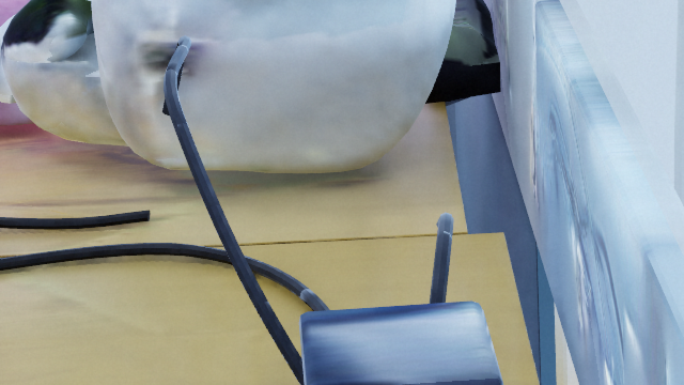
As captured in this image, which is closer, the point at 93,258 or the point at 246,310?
the point at 246,310

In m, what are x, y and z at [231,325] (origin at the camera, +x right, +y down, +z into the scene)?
(-0.035, 0.043, 0.806)

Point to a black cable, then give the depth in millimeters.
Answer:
(181, 249), 874 millimeters

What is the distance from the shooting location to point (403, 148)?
1.007 m

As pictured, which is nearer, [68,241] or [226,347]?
[226,347]

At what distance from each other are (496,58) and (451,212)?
7.23 inches

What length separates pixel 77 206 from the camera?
948 mm

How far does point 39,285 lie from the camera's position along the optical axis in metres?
0.857

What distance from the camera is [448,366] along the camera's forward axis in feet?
2.093

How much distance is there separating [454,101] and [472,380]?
462 mm

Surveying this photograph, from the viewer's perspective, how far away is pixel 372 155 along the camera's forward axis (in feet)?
3.159

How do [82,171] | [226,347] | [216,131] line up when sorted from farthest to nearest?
1. [82,171]
2. [216,131]
3. [226,347]

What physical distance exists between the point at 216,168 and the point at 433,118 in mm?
133

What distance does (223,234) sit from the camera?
0.748 metres

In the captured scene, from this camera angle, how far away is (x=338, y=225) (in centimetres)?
90.8

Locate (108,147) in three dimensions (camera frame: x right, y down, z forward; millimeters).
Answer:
(-96, -19, 1032)

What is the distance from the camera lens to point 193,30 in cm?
90.4
